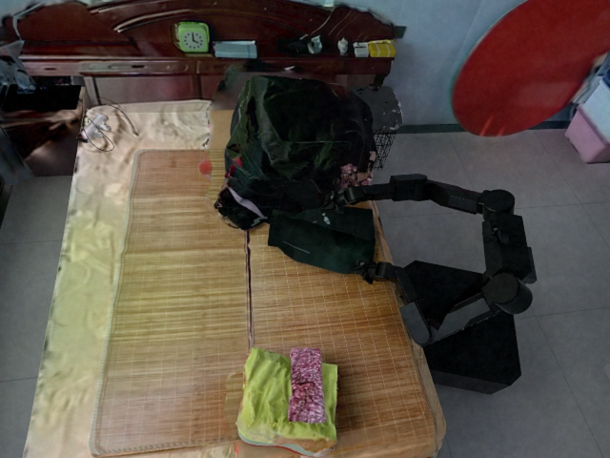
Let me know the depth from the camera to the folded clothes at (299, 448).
Close to 1.47 m.

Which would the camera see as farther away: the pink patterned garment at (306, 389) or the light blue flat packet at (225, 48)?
The light blue flat packet is further away.

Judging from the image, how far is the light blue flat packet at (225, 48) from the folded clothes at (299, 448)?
About 2.02 m apart.

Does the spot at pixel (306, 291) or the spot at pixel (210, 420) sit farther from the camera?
The spot at pixel (306, 291) is farther.

